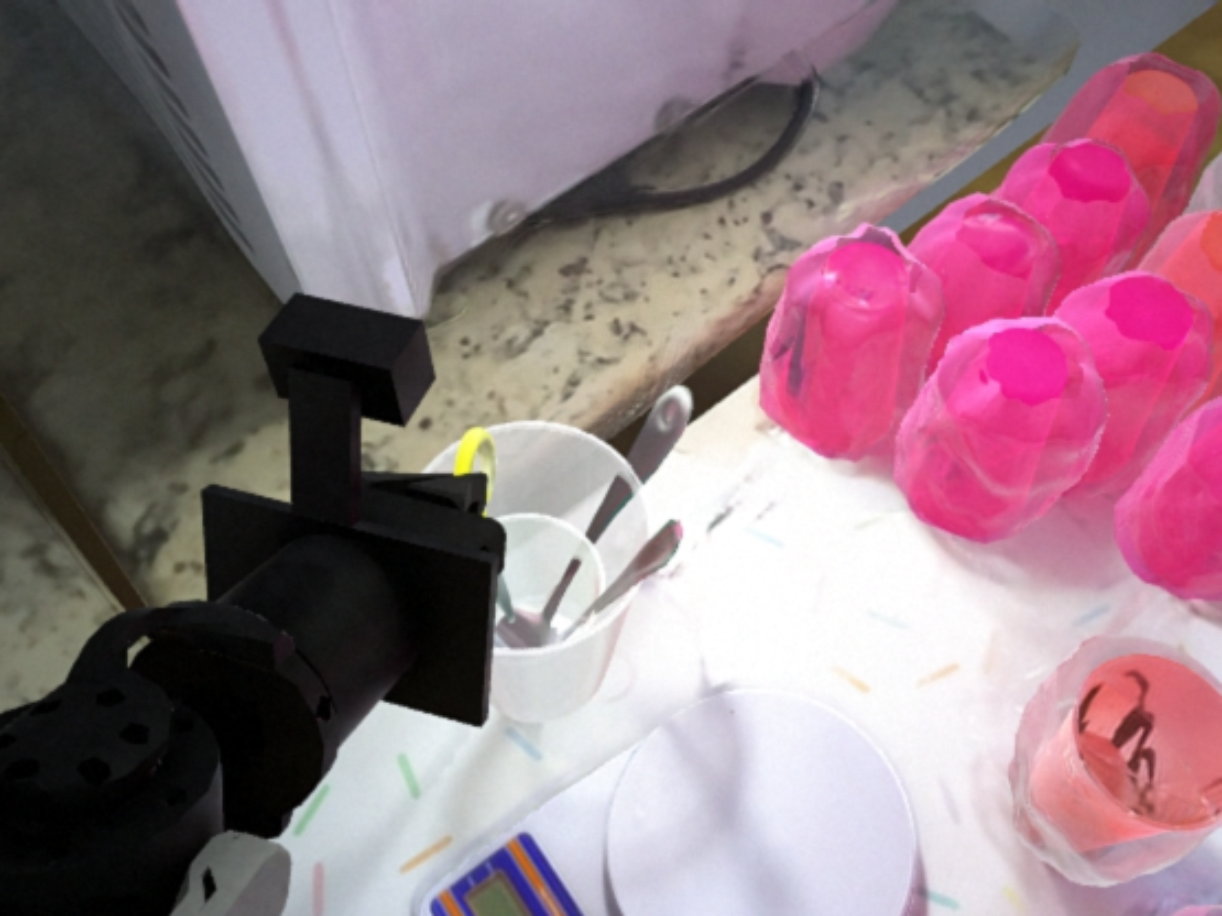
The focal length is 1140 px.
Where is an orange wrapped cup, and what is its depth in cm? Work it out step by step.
Pixel: (1115, 729)
Opposite edges: (1039, 858), (1209, 671)
Size in pixels = sqrt((1209 - 1039)^2 + (858 - 671)^2) = 253 px
Physical size: about 12.0 cm
Distance from the camera = focal length * physical size / size in pixels = 1140 * 12.0 / 253 = 54.1 cm
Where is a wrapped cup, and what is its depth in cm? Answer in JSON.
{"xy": [1196, 516], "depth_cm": 57.9}
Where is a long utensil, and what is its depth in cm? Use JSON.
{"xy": [644, 452], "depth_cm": 48.8}
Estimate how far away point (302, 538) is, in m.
0.37
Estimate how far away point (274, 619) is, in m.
0.32
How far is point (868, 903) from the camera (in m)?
0.51
